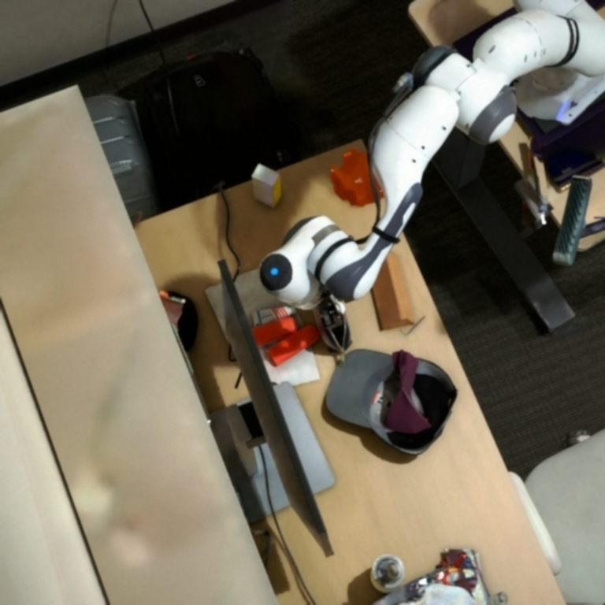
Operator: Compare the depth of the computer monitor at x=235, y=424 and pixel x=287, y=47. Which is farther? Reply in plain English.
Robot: Farther: pixel x=287, y=47
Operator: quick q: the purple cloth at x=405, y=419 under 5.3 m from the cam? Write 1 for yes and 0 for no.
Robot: 1
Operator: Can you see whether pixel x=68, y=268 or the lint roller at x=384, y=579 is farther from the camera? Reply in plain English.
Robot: The lint roller at x=384, y=579 is farther.
